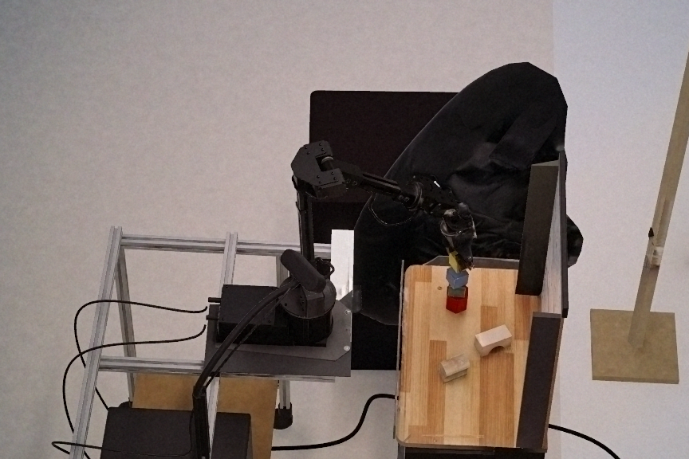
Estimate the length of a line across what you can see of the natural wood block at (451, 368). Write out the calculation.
Real size ~ 5.7 cm
Opposite edges: (439, 374), (469, 362)
Size in the image = sqrt((469 - 439)**2 + (374 - 362)**2) = 32 px
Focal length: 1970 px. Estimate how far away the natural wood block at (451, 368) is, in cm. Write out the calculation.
Depth = focal length * real size / size in the image = 1970 * 5.7 / 32 = 350.9 cm
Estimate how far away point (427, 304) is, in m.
3.539
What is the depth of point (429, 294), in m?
3.555
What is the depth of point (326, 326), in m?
3.379
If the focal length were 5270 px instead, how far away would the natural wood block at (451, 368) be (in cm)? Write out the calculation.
Depth = focal length * real size / size in the image = 5270 * 5.7 / 32 = 938.7 cm
